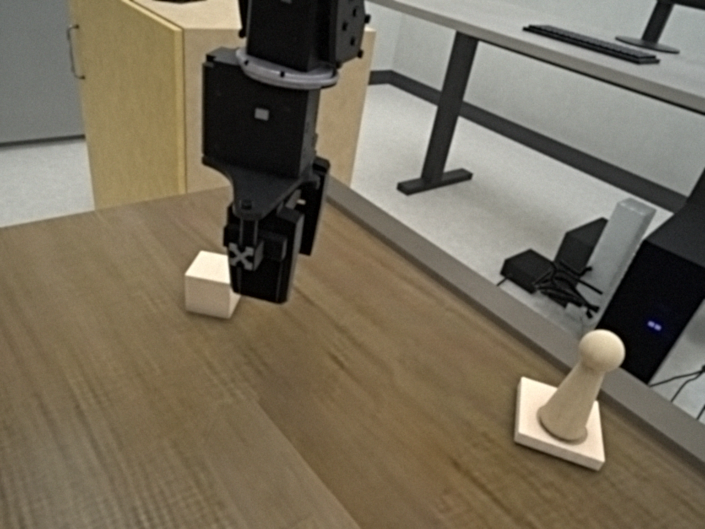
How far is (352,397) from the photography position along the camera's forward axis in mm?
292

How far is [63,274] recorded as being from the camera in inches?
13.39

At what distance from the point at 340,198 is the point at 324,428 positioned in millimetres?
251

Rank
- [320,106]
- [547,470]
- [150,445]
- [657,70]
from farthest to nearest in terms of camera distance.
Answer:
1. [657,70]
2. [320,106]
3. [547,470]
4. [150,445]

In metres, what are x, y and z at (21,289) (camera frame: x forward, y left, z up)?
(0.323, 0.203, -0.015)

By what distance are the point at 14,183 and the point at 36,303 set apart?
5.963ft

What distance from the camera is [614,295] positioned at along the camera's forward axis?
1190mm

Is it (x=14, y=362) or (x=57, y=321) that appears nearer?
(x=14, y=362)

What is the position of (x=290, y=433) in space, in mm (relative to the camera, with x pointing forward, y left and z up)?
(265, 31, -85)

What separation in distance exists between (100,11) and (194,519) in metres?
1.208

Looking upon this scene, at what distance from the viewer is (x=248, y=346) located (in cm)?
31.2

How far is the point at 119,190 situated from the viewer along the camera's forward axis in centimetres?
134.8

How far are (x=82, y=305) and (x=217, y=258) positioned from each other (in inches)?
3.31

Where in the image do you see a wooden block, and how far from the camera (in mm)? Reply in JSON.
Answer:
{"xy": [211, 279], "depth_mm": 314}

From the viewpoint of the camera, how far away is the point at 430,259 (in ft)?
1.353

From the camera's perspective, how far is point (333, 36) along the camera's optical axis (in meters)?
0.208

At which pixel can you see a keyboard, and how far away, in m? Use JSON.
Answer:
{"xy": [585, 44], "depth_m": 1.418}

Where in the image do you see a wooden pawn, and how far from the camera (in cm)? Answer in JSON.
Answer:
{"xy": [603, 358], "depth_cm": 24.8}

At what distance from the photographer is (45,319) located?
0.998 feet

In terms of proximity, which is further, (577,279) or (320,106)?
(577,279)
